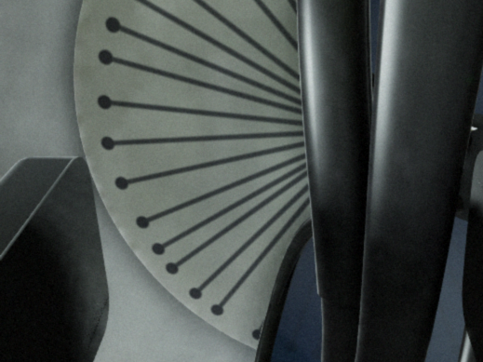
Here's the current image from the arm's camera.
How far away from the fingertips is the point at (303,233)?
Distance is 0.040 meters.

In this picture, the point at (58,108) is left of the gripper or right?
That's left.

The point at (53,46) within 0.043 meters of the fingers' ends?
nope

